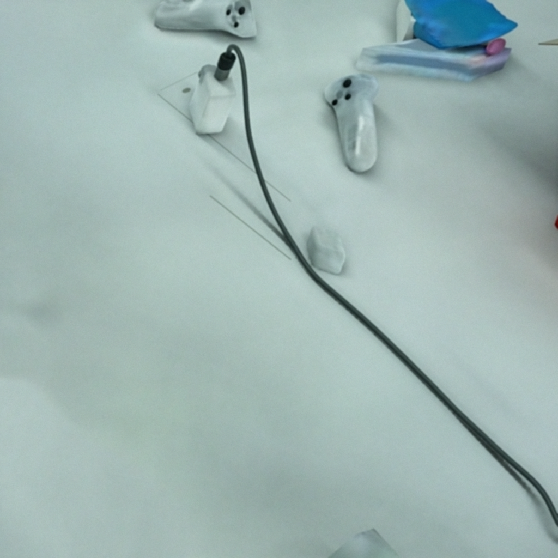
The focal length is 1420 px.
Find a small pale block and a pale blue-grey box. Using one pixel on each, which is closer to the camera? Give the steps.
Small pale block: at (320, 251), depth ≈ 152.3 cm
Pale blue-grey box: at (466, 70), depth ≈ 175.6 cm
Comparison: 152.3 < 175.6
Closer: small pale block
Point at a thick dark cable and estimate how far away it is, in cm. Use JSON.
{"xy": [244, 86], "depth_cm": 153.7}
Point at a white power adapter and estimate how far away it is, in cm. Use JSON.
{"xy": [215, 104], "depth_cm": 160.7}
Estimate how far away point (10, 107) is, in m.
1.635
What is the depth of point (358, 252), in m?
1.552
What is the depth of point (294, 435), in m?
1.380
